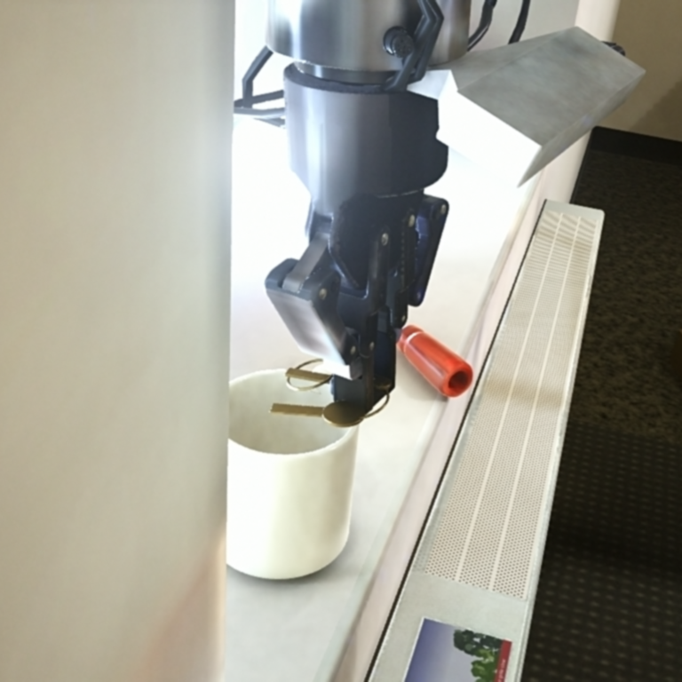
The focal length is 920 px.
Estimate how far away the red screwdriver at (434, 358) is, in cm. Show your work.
Actual size ≈ 3.1 cm
Endpoints: (420, 372), (446, 347)
Size in the image = √((446 - 420)² + (372 - 347)²) = 36 px
Distance from the camera = focal length · actual size / size in the image = 920 · 3.1 / 36 = 79.2 cm
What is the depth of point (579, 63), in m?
0.40
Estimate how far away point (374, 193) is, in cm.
39.7
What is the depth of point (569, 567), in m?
1.72
